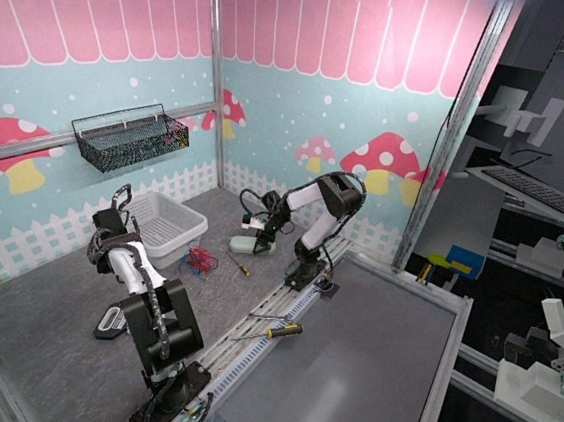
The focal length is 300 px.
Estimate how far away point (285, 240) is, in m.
1.313
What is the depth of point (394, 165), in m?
1.072
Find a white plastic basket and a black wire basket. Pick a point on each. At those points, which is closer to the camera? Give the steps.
White plastic basket: pixel (154, 195), depth ≈ 130.6 cm
Black wire basket: pixel (85, 150), depth ≈ 101.1 cm
Comparison: 101.1 < 130.6
Closer: black wire basket
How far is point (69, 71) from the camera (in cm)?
96.5
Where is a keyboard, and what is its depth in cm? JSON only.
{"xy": [538, 191], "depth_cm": 94.9}
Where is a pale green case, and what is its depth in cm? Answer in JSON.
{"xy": [243, 246], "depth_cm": 119.8}
